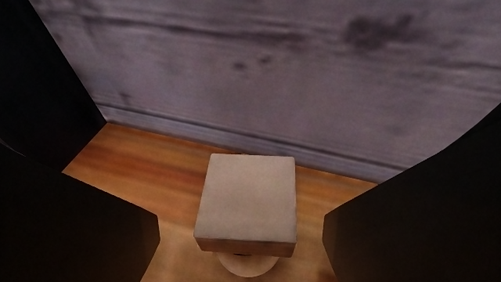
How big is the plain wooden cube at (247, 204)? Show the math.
True span ≈ 3.1 cm
Endpoints: (244, 254), (250, 155)
Span in pixels = √((250 − 244)² + (254 − 155)²) = 99 px
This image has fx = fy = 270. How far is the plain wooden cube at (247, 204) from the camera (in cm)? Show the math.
Distance from the camera = focal length × true span ÷ span in pixels = 270 × 3.1 ÷ 99 = 8.5 cm
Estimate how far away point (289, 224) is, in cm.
7.5
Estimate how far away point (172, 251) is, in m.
0.114
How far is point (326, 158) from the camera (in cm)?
12.7
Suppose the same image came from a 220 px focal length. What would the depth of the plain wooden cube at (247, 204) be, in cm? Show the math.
Distance from the camera = focal length × true span ÷ span in pixels = 220 × 3.1 ÷ 99 = 6.9 cm
